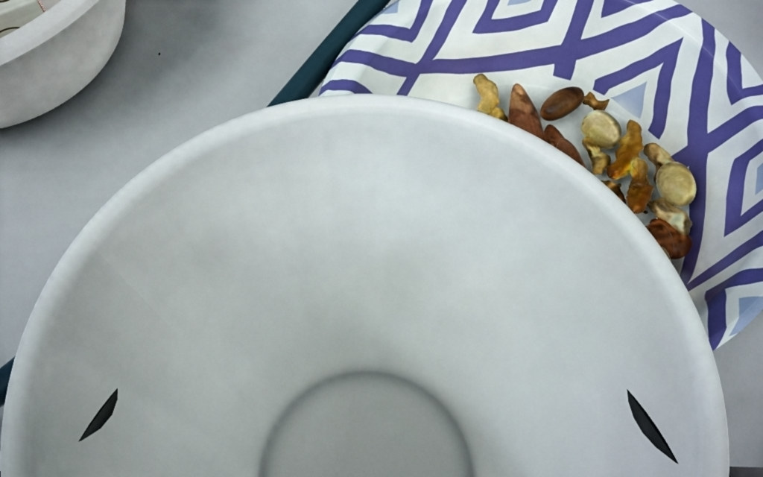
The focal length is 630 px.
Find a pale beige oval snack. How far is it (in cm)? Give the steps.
Pixel: (669, 188)
Endpoints: (675, 161), (675, 205)
Apparent size = 205 - 161 = 44 px
Actual size: about 1.5 cm
Depth = focal length * actual size / apparent size = 630 * 1.5 / 44 = 21.5 cm
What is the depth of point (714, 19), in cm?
26.6
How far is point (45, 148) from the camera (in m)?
0.234
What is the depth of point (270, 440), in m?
0.177
